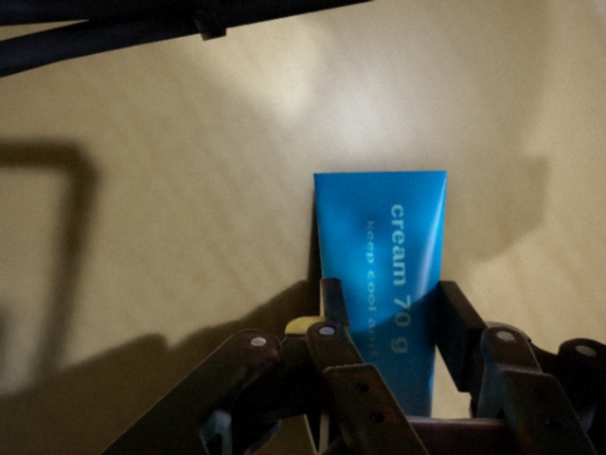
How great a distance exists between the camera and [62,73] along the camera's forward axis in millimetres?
140

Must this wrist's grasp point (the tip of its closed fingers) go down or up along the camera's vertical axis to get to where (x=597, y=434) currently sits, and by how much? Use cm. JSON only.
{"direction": "down", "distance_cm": 2.6}

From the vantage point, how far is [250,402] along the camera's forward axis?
116 millimetres

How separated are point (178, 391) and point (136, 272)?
0.213 feet

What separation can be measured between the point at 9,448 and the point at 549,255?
0.232 metres

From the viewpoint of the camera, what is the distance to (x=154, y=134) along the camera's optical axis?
15.0 centimetres

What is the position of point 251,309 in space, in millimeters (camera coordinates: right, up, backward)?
(-19, -30, -166)

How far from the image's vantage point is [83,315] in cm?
14.6

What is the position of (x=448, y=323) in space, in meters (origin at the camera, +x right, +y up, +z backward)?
(0.048, -0.032, -0.148)

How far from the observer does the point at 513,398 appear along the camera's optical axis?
91 mm

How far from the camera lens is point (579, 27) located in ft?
0.709

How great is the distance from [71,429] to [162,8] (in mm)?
137

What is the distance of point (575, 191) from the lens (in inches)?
8.71

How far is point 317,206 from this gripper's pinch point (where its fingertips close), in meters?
0.044

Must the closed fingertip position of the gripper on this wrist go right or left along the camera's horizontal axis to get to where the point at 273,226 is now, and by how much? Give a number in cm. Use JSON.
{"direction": "left", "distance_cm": 4.2}

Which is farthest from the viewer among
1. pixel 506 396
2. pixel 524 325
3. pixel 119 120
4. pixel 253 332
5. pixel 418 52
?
pixel 524 325

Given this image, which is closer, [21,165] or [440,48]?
[21,165]

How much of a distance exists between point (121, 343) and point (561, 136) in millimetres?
213

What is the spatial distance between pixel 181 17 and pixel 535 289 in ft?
0.672

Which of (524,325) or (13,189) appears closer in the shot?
(13,189)

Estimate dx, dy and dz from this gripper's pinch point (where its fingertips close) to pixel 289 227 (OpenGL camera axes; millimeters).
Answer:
(-36, 28, 0)

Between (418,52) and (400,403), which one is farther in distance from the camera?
(418,52)

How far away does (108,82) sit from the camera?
145 mm

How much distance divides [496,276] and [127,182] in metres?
0.163

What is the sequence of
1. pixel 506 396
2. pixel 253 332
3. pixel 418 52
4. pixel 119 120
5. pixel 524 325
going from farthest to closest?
pixel 524 325 > pixel 418 52 > pixel 119 120 > pixel 253 332 > pixel 506 396

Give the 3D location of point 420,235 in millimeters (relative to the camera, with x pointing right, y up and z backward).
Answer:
(43, -3, -162)

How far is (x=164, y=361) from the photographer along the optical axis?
15.6cm
